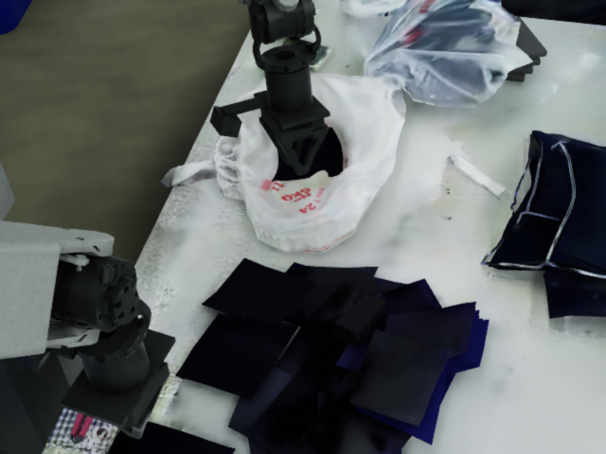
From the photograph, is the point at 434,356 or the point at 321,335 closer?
the point at 434,356

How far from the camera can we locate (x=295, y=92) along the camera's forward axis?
3.458 ft

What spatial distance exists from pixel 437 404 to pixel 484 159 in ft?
1.658

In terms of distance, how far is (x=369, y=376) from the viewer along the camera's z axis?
101.2cm

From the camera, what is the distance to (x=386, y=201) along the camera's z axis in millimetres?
1308

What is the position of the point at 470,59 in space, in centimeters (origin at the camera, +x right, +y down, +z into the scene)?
(27.4, -27.5, 139.0)

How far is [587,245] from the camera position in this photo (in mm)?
1130

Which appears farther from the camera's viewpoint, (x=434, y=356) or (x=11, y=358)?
(x=11, y=358)

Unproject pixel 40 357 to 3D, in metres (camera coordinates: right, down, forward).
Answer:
(-0.249, 0.124, 0.802)

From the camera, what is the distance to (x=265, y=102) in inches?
43.24

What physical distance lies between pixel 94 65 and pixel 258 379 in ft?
6.924

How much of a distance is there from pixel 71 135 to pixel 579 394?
198.9 cm

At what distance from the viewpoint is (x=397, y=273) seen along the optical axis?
1205 mm

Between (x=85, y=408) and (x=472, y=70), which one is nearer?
(x=85, y=408)

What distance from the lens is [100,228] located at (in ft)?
7.761

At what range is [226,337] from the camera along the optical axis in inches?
44.06

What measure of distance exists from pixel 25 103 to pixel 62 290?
226.7cm
